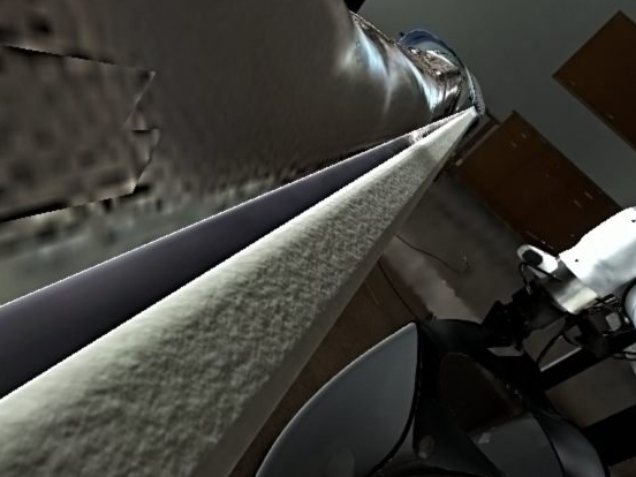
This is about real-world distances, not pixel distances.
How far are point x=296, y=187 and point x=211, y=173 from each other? about 0.041 meters
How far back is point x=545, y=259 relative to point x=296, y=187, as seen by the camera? about 0.542 meters
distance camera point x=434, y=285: about 2.258 meters
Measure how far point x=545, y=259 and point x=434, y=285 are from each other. about 1.638 meters
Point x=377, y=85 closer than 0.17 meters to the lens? no
